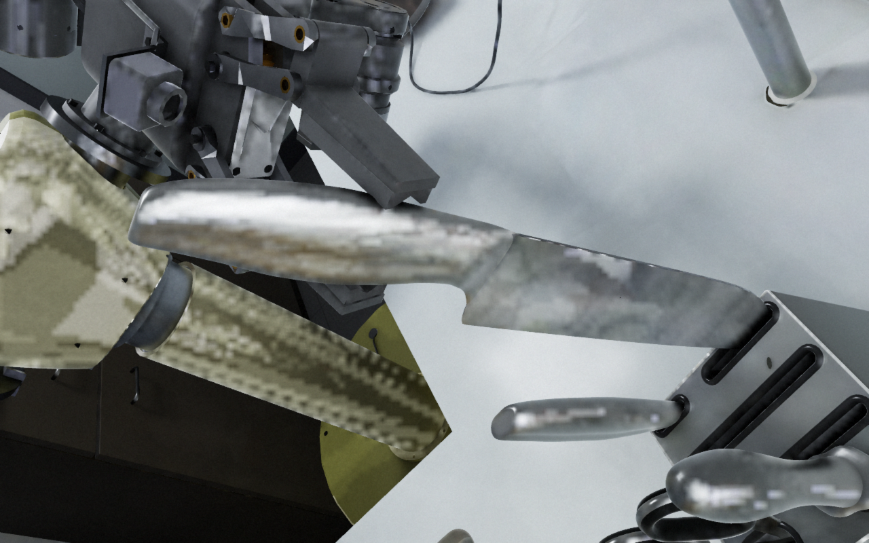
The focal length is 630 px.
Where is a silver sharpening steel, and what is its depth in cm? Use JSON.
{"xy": [730, 472], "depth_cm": 22.1}
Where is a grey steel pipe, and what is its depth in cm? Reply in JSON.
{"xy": [757, 27], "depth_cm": 53.2}
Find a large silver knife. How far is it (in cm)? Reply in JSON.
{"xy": [470, 262], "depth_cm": 24.4}
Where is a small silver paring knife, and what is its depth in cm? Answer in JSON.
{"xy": [632, 416], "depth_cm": 32.8}
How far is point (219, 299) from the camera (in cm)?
95.6
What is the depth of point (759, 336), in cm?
31.2
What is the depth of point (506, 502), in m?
0.607
